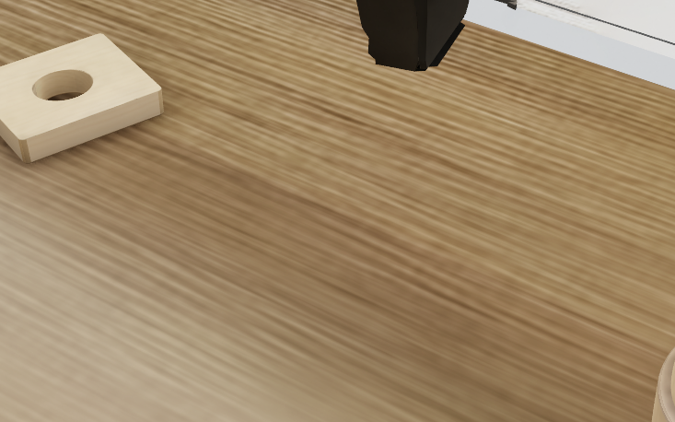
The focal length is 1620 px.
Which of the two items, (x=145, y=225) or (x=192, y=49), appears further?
(x=192, y=49)

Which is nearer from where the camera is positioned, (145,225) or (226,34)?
(145,225)

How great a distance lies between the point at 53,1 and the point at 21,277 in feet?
0.503

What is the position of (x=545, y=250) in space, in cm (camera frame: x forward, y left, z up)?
(43.2, -5.6, -1.0)

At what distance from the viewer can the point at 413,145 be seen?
18.77 inches

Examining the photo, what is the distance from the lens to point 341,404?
38.9 centimetres

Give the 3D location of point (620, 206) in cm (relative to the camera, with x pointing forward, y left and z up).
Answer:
(44.6, -7.8, 0.1)

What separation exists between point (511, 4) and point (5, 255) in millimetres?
209

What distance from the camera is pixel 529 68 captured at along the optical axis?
507 mm

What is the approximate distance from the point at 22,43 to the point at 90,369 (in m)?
0.169

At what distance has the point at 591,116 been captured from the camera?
483 millimetres

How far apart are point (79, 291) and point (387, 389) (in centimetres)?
9.2

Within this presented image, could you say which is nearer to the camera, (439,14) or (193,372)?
(439,14)

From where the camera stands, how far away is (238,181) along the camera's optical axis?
467 millimetres

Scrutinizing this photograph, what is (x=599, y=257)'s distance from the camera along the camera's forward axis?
428 millimetres

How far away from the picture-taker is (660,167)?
460 mm

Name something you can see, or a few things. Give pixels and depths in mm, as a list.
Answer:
- square wooden plate (19, 109): 489 mm

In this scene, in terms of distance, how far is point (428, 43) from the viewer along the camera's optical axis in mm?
300
